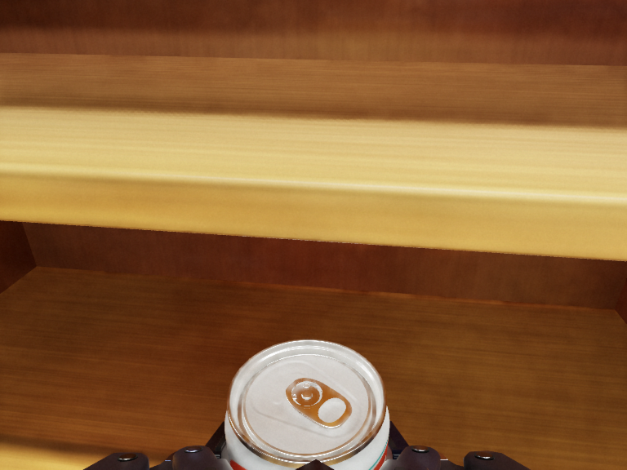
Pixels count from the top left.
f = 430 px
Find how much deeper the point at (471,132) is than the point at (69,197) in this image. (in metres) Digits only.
0.045
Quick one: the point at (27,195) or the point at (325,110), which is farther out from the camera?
point at (325,110)
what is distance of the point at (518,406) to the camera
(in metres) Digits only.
0.448
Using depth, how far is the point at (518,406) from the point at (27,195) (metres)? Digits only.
0.470
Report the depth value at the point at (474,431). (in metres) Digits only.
0.422
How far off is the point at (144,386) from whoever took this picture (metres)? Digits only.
0.469
